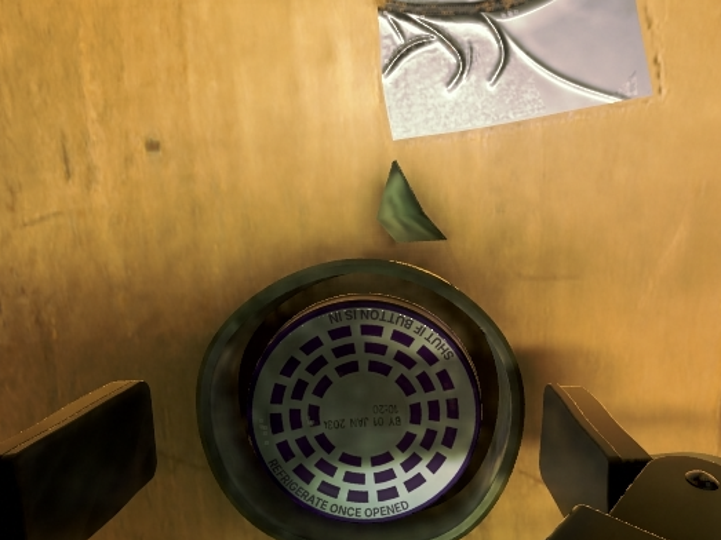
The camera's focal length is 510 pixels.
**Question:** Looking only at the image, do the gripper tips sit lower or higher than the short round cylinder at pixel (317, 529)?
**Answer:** Higher.

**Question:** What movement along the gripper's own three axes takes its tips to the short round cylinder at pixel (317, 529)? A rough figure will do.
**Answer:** 1 cm to the left, 4 cm down, 1 cm forward.

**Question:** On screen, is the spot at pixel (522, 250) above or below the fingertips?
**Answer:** Above.

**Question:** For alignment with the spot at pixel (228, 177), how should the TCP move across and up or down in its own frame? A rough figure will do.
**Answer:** 4 cm to the left, 6 cm up.

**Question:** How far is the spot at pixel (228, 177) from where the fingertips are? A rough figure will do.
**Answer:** Approximately 7 cm.

